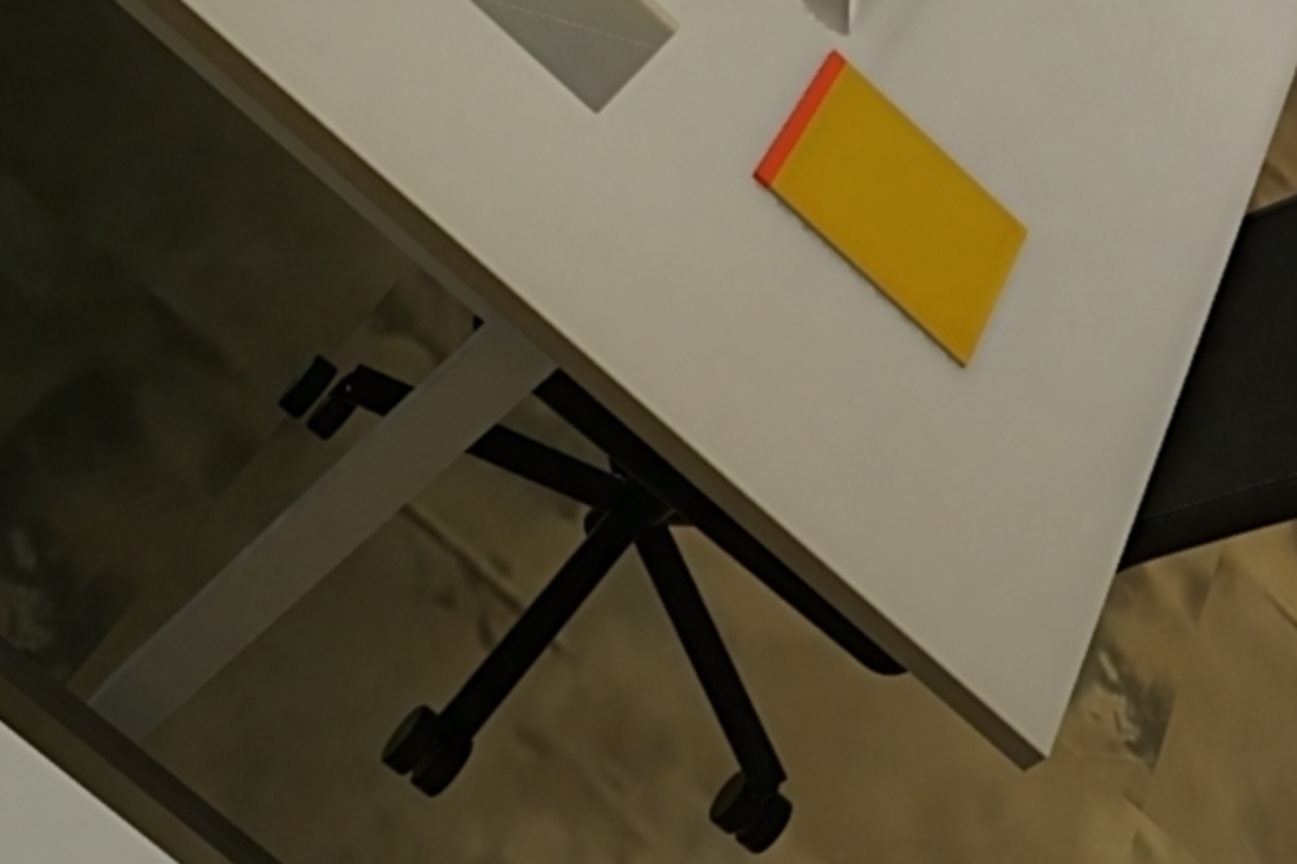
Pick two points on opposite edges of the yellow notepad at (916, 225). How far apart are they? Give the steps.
True size ~ 21.2 cm
Edge pixels: (793, 112), (997, 299)
Apparent size = sqrt((997 - 793)**2 + (299 - 112)**2) = 277 px
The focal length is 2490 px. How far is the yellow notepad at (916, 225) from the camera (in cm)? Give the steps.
Distance = focal length * true size / apparent size = 2490 * 21.2 / 277 = 190.6 cm
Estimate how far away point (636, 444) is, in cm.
193.6
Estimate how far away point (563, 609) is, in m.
2.282
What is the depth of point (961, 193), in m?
1.942
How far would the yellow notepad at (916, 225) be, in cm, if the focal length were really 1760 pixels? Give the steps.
Distance = focal length * true size / apparent size = 1760 * 21.2 / 277 = 134.7 cm
